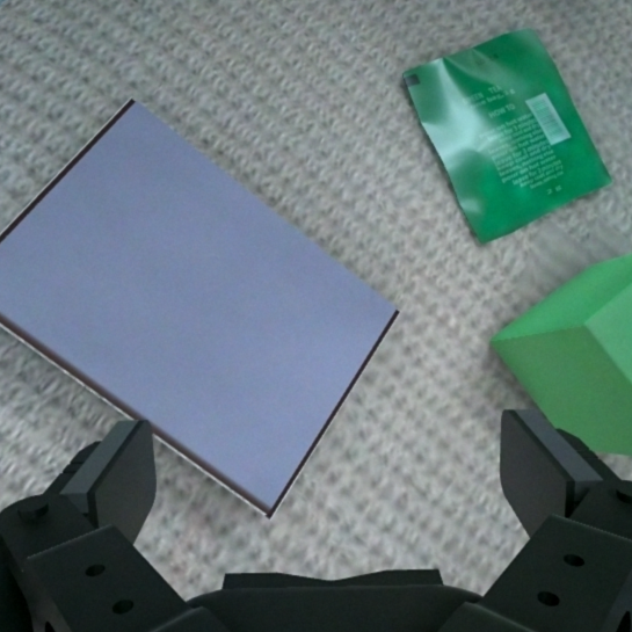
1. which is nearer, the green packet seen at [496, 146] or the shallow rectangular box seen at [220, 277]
the shallow rectangular box
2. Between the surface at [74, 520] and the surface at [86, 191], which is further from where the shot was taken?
the surface at [86, 191]
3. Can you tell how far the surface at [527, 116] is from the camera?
approx. 306mm
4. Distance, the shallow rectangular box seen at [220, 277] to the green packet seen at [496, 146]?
approx. 168mm
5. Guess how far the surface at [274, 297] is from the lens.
approx. 220mm
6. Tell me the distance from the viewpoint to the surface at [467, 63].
approx. 303mm
